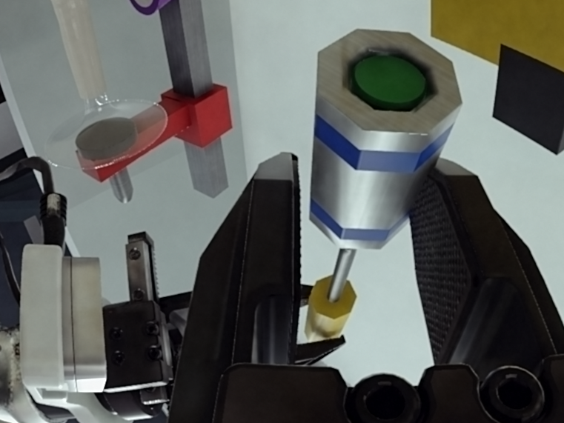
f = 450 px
Prompt: How far off is the sleeve at (x=353, y=137) from whoever took this picture? Tell me briefly.
Response: It's roughly 6.9 centimetres from the lens.

Prompt: How far off is the point at (x=428, y=113) from whoever took this picture? Tell me briefly.
Response: It's roughly 6.7 centimetres from the lens.

Prompt: How far off is the point at (x=62, y=402) from whoever took this picture? Tell me briefly.
Response: It's roughly 14.9 centimetres from the lens.

